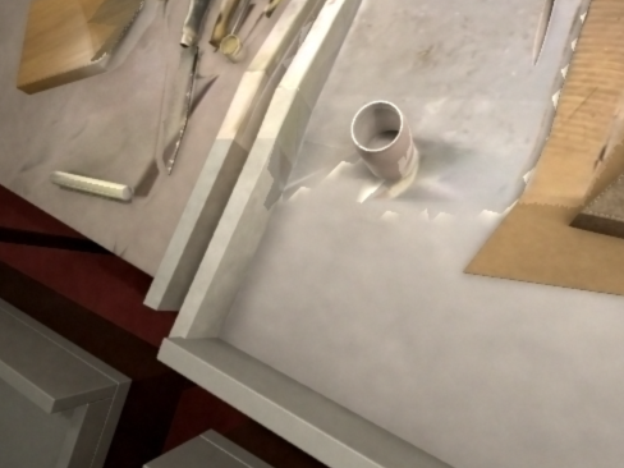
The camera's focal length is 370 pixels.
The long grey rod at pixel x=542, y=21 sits 37.7 centimeters from the camera.
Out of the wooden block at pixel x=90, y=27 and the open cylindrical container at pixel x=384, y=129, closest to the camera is the open cylindrical container.
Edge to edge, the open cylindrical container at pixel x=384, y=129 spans 5.4 centimeters.
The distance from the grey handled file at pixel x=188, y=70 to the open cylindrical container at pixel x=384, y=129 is 31.4 centimeters.
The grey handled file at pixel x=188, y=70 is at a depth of 52.8 centimeters.
